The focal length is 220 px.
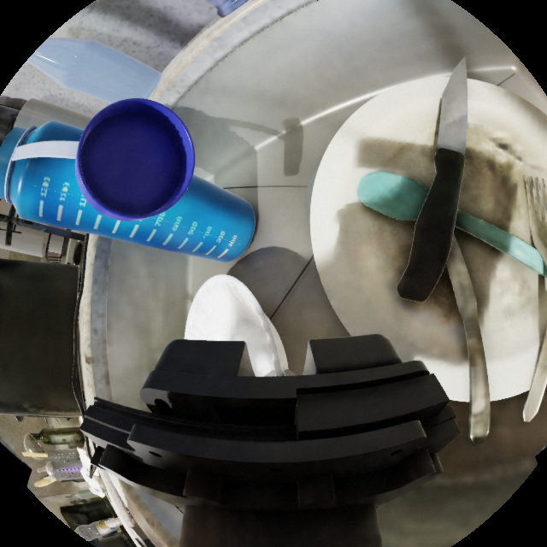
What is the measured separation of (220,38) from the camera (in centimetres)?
11.8

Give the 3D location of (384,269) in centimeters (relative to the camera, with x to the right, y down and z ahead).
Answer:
(8.6, -0.3, 15.9)

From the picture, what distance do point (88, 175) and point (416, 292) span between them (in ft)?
0.679

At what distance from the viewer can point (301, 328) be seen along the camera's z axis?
0.690 ft

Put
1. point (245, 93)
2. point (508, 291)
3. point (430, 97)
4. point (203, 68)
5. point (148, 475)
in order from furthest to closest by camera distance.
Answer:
point (245, 93)
point (203, 68)
point (430, 97)
point (508, 291)
point (148, 475)

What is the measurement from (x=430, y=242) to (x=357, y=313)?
72mm

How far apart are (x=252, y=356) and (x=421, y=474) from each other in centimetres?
20.8

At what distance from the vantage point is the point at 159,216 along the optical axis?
6.73 inches

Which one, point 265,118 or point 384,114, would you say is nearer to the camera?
point 384,114

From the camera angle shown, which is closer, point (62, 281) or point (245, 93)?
point (245, 93)

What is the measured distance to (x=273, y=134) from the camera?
264 millimetres

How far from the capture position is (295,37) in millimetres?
124

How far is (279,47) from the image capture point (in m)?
0.136

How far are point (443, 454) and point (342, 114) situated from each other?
0.358 metres

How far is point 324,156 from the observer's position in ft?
0.597

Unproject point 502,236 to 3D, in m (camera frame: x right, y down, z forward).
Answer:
(0.162, -0.026, 0.098)

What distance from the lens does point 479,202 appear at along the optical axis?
0.384 ft

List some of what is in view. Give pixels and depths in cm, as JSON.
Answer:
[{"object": "metal utensil", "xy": [479, 396], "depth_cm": 8.2}, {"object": "blue water bottle", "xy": [146, 179], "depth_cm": 10.7}, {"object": "teal spoon", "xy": [408, 200], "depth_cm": 14.8}, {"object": "black handled knife", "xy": [448, 171], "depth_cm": 11.0}, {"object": "pale blue bottle", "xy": [108, 83], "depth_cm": 14.3}]
